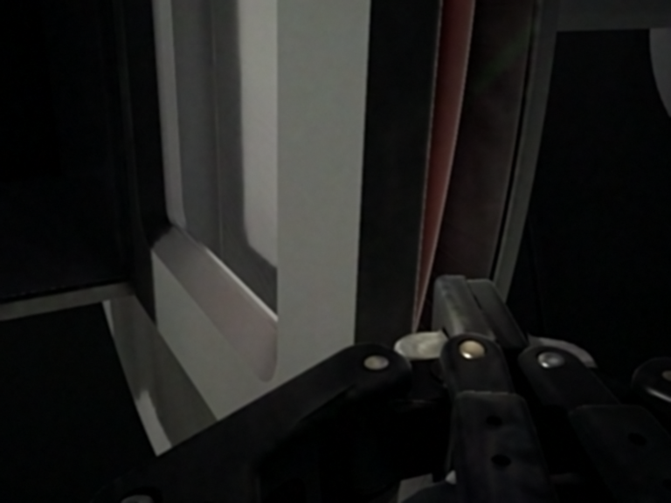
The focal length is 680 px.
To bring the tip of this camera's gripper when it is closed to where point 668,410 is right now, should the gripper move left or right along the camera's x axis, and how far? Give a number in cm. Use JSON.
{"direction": "right", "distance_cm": 2.3}

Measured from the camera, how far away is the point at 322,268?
0.599ft

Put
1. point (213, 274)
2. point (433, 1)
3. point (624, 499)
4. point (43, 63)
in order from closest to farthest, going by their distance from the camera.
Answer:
point (624, 499) < point (433, 1) < point (213, 274) < point (43, 63)

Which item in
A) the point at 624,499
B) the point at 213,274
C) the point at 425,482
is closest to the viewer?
the point at 624,499

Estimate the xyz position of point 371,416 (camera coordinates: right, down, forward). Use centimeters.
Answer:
(0.6, 2.7, 11.3)

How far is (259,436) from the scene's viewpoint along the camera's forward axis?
0.097 meters

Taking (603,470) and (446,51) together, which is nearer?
(603,470)

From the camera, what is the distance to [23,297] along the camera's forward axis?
37.4 cm

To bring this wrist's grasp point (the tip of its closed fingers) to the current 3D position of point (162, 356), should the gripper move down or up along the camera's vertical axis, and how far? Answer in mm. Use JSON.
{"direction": "down", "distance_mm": 80}

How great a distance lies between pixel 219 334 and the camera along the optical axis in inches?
10.72

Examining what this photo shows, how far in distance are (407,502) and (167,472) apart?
0.033 m

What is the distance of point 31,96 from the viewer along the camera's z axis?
0.554 metres

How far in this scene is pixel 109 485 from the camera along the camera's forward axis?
85 millimetres

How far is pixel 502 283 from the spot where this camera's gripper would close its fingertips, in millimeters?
34

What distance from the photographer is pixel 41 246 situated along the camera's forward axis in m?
0.433

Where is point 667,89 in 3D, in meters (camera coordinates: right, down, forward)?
(0.617, -0.301, 1.256)

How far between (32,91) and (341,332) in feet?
1.557

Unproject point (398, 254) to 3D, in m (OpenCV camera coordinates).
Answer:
(0.016, 0.001, 0.172)

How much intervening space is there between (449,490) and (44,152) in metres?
0.560

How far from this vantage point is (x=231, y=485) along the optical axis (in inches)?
3.41

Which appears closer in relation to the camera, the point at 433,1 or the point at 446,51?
the point at 433,1

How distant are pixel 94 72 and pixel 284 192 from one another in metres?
0.235

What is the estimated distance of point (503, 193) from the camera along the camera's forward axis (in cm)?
18.7

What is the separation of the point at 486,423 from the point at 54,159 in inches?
22.08

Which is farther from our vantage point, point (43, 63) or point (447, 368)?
point (43, 63)

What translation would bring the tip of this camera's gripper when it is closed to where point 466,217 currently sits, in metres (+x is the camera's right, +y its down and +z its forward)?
(0.007, -0.026, 0.034)

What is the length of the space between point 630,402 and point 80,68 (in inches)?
15.33
